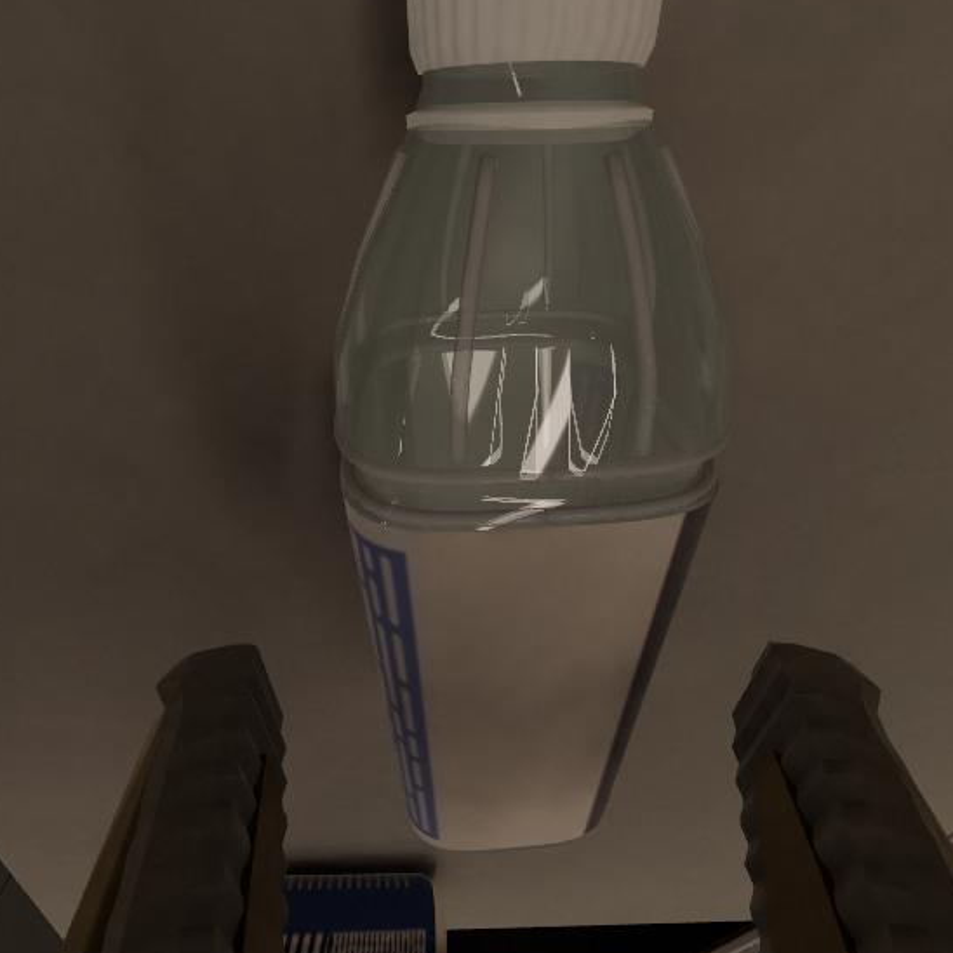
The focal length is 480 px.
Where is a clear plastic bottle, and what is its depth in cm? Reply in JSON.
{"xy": [520, 192], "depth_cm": 5.1}
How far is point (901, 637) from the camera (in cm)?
19.3
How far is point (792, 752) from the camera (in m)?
0.077
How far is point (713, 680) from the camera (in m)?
0.202
